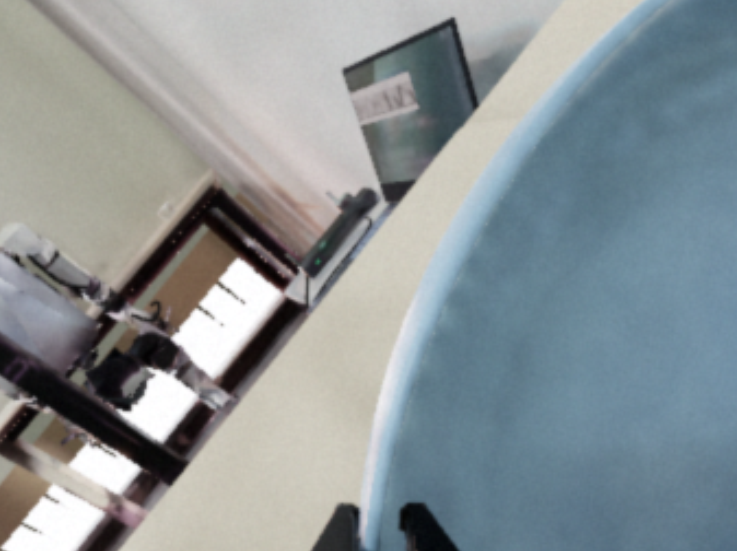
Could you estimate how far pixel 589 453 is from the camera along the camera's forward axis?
145mm

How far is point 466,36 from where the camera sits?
1.010m

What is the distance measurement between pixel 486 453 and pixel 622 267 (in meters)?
0.047

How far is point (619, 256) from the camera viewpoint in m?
0.136

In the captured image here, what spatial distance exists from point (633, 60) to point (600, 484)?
0.089m

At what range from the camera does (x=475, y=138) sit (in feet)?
2.240

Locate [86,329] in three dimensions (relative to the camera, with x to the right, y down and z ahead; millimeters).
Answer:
(-663, 129, 1572)

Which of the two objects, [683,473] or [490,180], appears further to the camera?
[683,473]

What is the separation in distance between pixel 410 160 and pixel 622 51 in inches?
36.77

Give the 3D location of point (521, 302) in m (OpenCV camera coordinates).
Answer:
(0.029, 0.005, 0.126)

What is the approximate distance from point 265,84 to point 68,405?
1025mm

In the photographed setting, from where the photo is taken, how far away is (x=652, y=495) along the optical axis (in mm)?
160

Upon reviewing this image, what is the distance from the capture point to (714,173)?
0.145 m

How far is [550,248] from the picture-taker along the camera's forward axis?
0.127m

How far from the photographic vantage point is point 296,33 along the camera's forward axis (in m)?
1.471

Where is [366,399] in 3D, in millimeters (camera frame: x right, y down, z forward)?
(-2, 94, 497)

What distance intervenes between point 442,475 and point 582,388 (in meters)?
0.037

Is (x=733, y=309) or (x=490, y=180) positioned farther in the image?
(x=733, y=309)

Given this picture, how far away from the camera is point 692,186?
0.467ft

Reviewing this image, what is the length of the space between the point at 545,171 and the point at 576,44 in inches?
23.32
